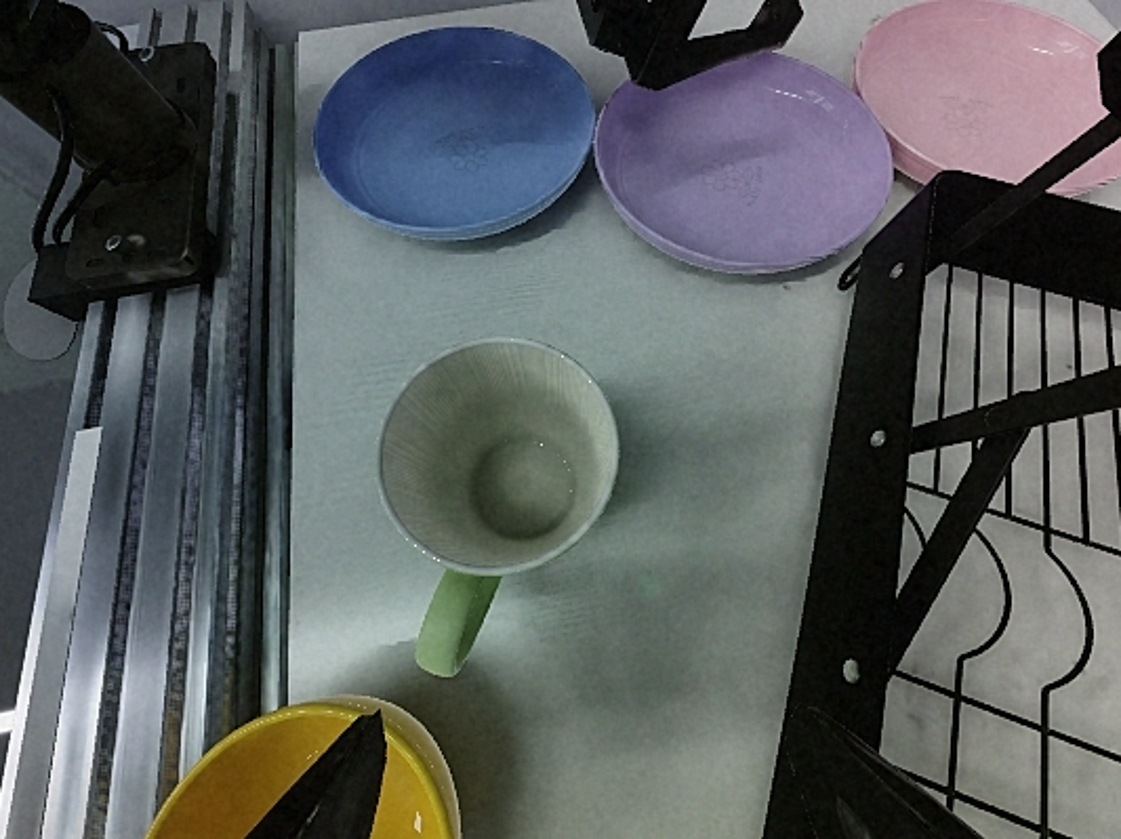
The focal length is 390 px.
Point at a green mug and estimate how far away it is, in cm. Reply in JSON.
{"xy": [497, 430], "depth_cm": 21.8}
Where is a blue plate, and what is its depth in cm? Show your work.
Position in the image: (377, 146)
Endpoints: (313, 132), (595, 132)
Apparent size = 595 - 313 = 282 px
True size ~ 20.3 cm
Distance = focal length * true size / apparent size = 390 * 20.3 / 282 = 28.1 cm
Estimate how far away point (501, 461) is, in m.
0.23
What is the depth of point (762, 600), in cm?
20.7
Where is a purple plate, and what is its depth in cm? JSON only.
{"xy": [737, 133], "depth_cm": 30.2}
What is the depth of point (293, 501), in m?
0.23
